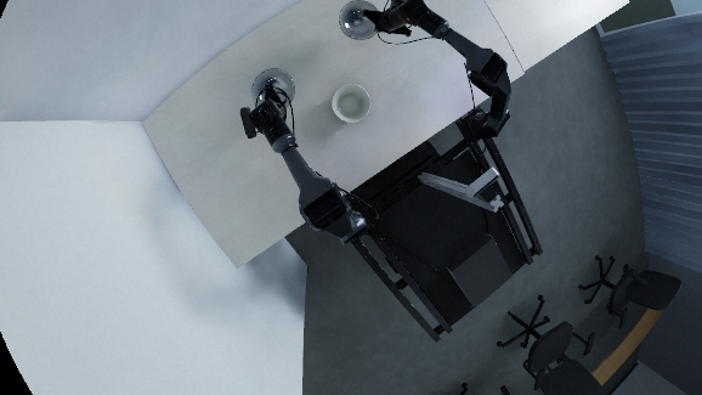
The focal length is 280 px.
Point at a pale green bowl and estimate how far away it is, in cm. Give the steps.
Position in the image: (355, 103)
Edges: (331, 103), (370, 103)
Size in pixels = 370 - 331 = 39 px
Physical size ~ 13.2 cm
Distance = focal length * physical size / size in pixels = 280 * 13.2 / 39 = 94.8 cm
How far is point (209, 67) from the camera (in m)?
0.849
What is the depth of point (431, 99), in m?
1.042
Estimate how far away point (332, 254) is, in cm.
182.0
